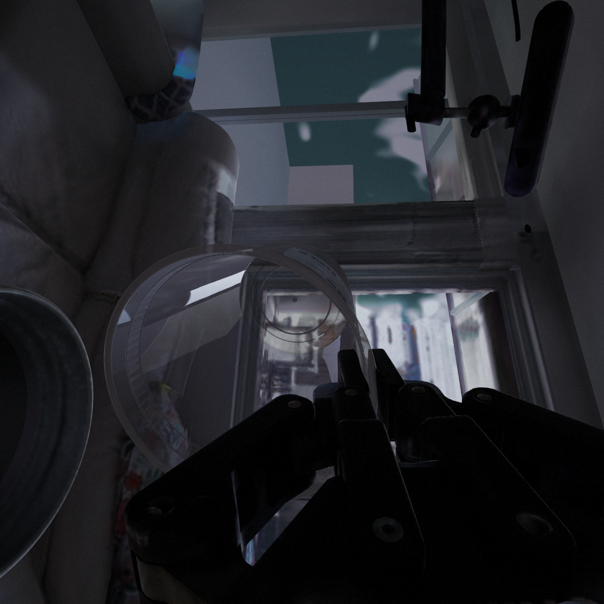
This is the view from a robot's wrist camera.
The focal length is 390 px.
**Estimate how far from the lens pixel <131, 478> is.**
I'd estimate 41.3 in.

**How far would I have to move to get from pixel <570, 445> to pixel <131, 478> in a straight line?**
It's about 46.4 in.

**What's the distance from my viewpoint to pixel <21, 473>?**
Somewhere near 6.3 in.

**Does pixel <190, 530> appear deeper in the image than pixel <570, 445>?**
no

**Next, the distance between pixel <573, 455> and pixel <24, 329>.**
approx 7.7 in

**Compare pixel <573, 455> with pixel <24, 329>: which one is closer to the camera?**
Should be pixel <573, 455>.

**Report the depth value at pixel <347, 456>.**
Looks like 3.4 in.

